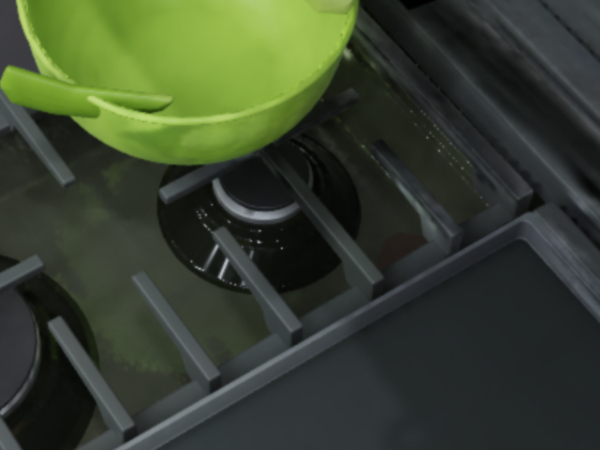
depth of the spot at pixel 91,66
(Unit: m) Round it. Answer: ~0.77 meters.
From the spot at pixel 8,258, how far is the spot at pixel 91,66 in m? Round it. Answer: ~0.13 meters.
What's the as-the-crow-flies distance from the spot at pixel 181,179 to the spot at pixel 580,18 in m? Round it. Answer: ~0.27 meters.
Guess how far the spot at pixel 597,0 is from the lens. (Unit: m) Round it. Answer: ~0.77 meters.
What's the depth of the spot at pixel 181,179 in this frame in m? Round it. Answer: ~0.73 meters.
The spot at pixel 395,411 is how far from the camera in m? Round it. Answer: ~0.68 meters.
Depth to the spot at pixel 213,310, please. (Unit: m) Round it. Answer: ~0.77 meters.
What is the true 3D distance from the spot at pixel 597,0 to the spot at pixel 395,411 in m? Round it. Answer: ~0.29 meters.
